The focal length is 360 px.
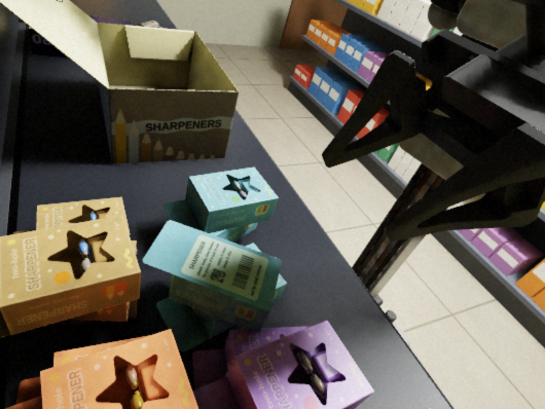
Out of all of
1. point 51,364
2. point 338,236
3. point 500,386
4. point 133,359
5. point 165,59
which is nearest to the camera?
point 133,359

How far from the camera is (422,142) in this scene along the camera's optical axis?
0.876m

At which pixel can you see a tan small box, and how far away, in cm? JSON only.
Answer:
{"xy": [51, 259], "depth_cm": 23.4}

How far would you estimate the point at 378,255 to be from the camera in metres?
1.211

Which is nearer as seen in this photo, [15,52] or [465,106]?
[465,106]

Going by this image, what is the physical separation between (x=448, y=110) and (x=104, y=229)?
0.838ft

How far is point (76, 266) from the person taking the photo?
236mm

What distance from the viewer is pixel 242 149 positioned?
0.515 metres

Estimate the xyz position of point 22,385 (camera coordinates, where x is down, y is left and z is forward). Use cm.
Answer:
(12.4, 17.2, 22.9)

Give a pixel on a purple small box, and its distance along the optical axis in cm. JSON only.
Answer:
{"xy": [310, 370], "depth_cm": 24.2}

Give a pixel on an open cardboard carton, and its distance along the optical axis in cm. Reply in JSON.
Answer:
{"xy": [154, 120], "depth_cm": 40.0}

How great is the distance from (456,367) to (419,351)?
0.155 metres

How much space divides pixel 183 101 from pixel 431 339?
5.537ft

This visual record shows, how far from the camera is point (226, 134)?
1.507ft

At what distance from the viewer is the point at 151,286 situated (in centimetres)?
31.4

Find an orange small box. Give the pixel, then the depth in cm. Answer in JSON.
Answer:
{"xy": [124, 400], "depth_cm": 21.7}

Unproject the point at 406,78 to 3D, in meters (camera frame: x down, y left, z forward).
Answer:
(-0.078, -0.081, 0.229)

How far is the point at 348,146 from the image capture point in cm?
25.4

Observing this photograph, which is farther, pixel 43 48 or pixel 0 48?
pixel 43 48

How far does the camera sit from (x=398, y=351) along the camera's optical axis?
34.3 centimetres

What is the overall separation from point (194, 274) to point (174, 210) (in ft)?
0.341

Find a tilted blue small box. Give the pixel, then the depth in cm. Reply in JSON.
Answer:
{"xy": [217, 275], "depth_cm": 26.7}
